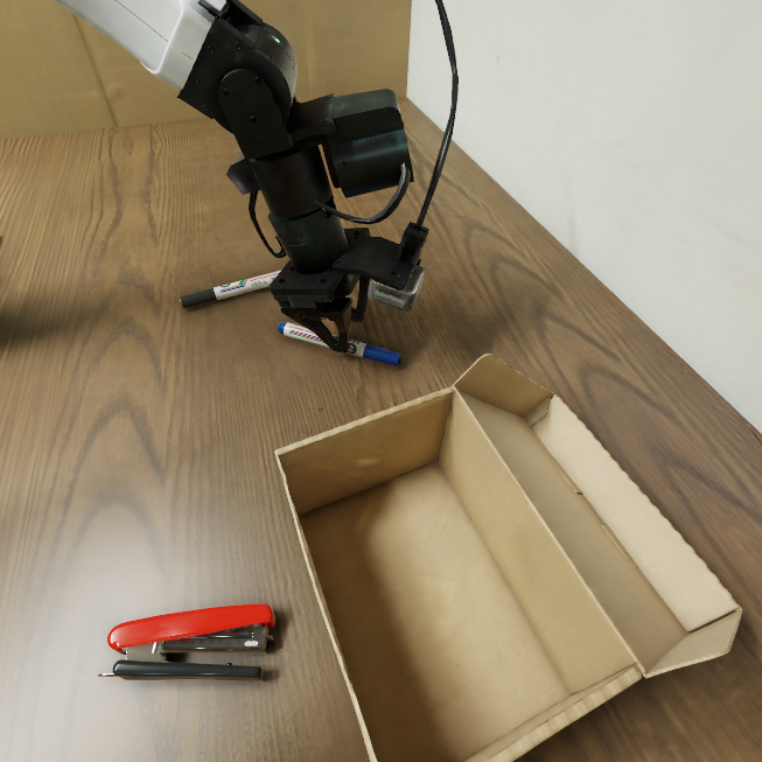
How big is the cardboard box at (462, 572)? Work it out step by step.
True size ≈ 25.9 cm
Endpoints: (333, 645), (629, 479)
Size in pixels = √((629 − 333)² + (645 − 479)²) = 339 px
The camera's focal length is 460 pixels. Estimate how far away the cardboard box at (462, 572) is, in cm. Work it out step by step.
Depth = focal length × true size / size in pixels = 460 × 25.9 / 339 = 35.1 cm
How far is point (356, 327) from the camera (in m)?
0.53
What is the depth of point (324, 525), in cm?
37.0
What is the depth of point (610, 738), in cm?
28.6
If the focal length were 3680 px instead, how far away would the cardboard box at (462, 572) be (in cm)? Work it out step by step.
Depth = focal length × true size / size in pixels = 3680 × 25.9 / 339 = 281.2 cm
